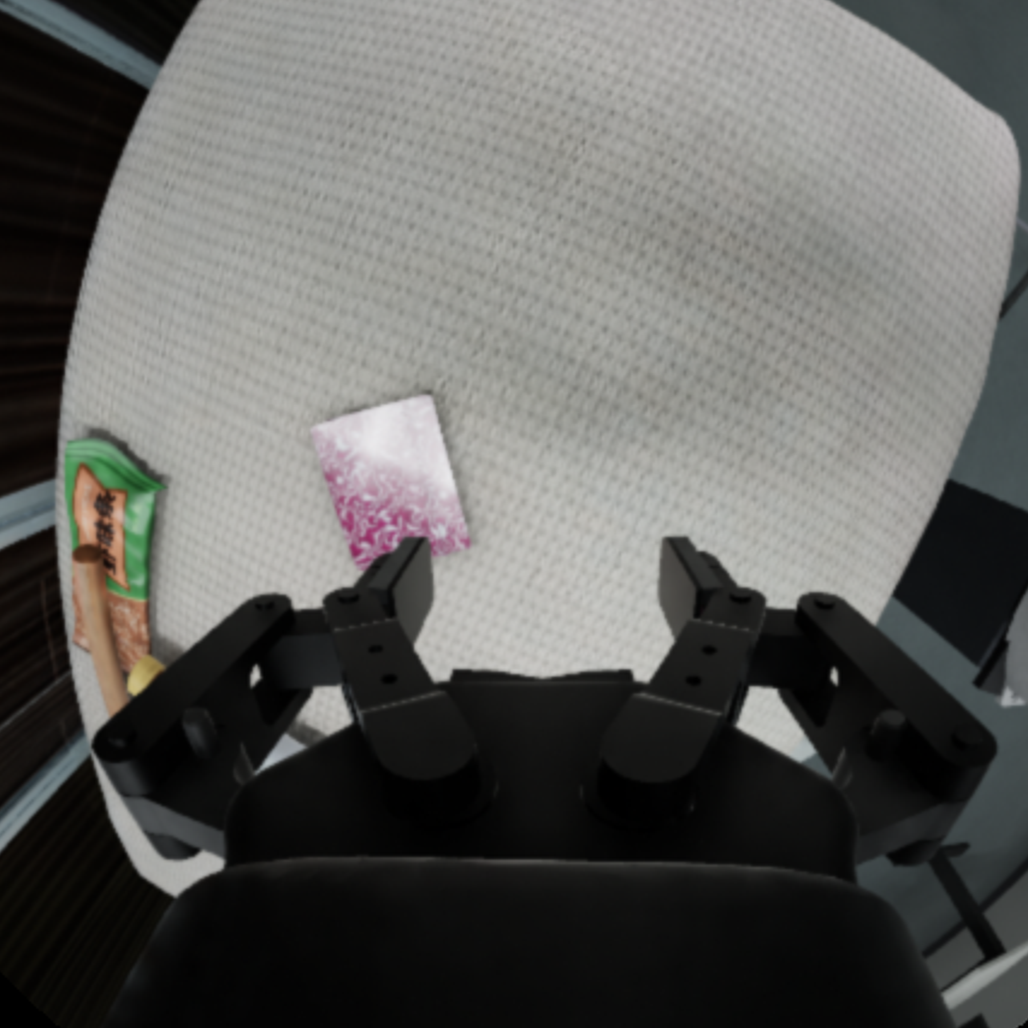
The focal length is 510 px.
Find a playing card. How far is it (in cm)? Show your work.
Position in the image: (448, 504)
Edges: (415, 397), (461, 551)
Size in the image = √((461 - 415)² + (551 - 397)²) = 161 px
Physical size ≈ 8.6 cm
Distance from the camera = focal length · physical size / size in the image = 510 · 8.6 / 161 = 27.2 cm
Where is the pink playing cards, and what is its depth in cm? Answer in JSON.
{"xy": [345, 446], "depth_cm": 26.4}
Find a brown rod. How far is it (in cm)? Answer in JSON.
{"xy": [83, 562], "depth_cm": 24.9}
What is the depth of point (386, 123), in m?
0.235
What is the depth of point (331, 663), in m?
0.099
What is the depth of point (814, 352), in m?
0.255
